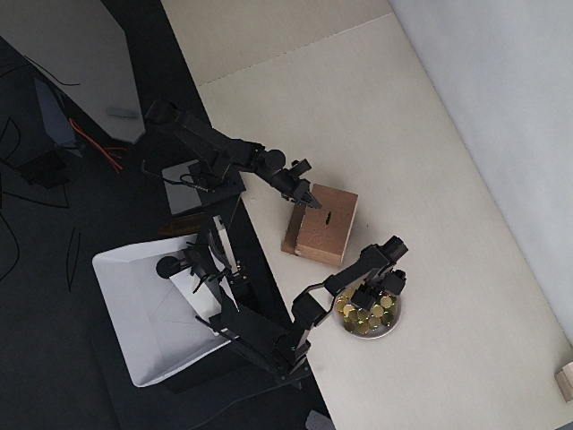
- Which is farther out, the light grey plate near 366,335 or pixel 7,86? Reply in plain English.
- Pixel 7,86, I'd say.
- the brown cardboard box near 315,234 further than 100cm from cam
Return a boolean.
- true
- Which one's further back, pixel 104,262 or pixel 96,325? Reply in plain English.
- It would be pixel 96,325.
